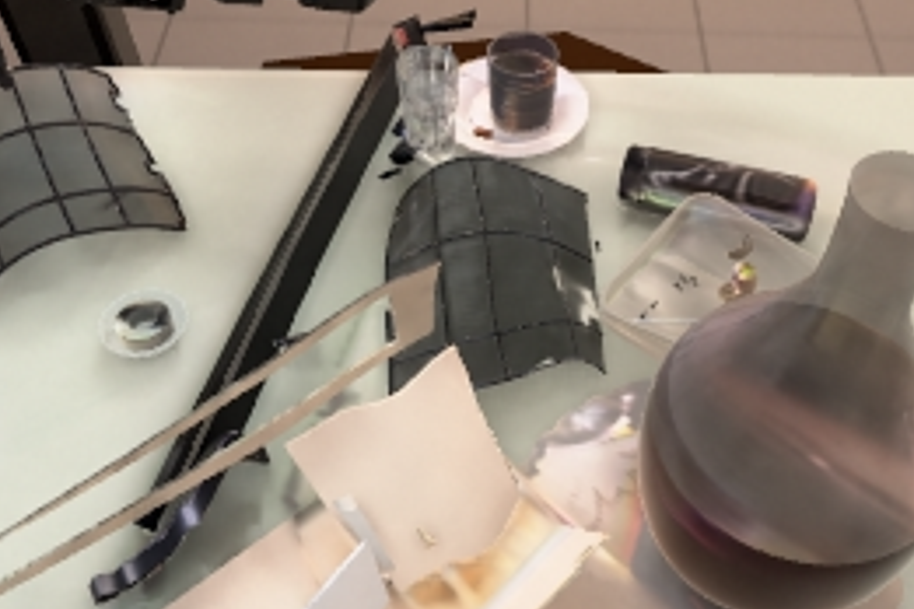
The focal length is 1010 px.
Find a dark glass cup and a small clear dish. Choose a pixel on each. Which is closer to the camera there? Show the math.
Dark glass cup: pixel (516, 85), depth ~ 115.9 cm
Small clear dish: pixel (180, 316), depth ~ 102.4 cm
Compare the depths: 102.4 < 115.9
Closer: small clear dish
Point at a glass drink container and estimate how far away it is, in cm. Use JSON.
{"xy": [842, 491], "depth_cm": 68.1}
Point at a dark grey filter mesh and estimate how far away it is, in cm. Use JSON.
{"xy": [57, 183], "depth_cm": 106.7}
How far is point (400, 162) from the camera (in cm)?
114.7
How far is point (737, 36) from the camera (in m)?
2.62
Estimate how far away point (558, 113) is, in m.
1.25
